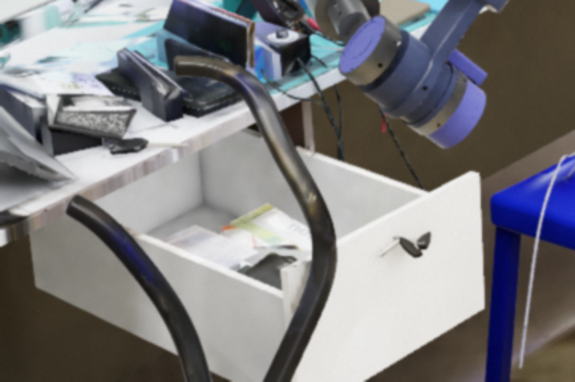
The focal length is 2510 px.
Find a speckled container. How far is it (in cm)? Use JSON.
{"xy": [80, 120], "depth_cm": 300.1}
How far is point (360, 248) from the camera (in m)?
2.893
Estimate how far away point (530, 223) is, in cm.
341.5
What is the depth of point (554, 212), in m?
3.393
